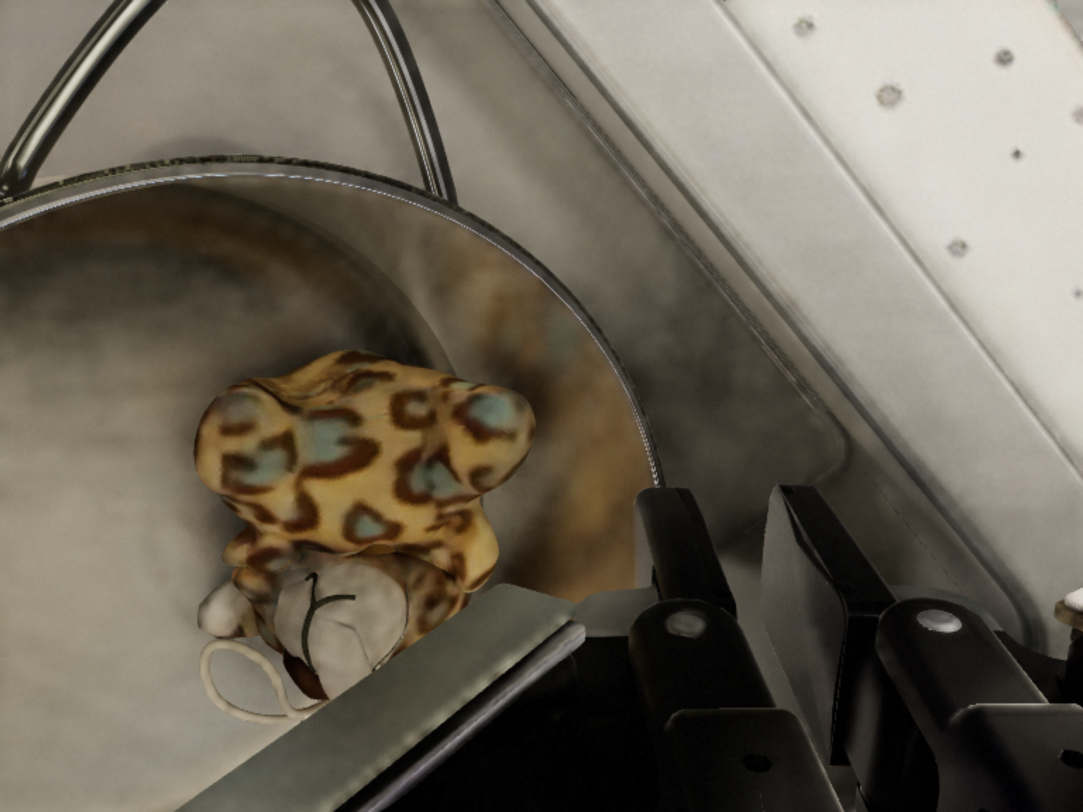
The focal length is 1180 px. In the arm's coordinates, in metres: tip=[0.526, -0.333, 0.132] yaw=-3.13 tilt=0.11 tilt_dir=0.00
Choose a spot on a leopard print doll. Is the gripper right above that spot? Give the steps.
Leopard print doll: pixel (377, 470)
Where the gripper would land: (704, 440)
Error right in the picture ≈ -0.052 m
Error up in the picture ≈ 0.007 m, after correcting for the viewing angle (in raw pixels, the point is below the landing spot)
Picture right, in the arm's axes = (cos(yaw), sin(yaw)) = (cos(-3.13), sin(-3.13)) = (-1.000, -0.012)
Picture up, in the arm's axes = (-sin(yaw), cos(yaw)) = (0.012, -1.000)
Move = error right × picture right + error up × picture up = -0.052 × (-1.000, -0.012) + 0.007 × (0.012, -1.000) = (0.052, -0.006) m
New position = tip + move = (0.526, -0.333) + (0.052, -0.006) = (0.578, -0.339) m
Length of the move = √(0.052² + (-0.006)²) = 0.052 m
Lined up (within 0.02 m)? 0.052 ≥ 0.02, so no
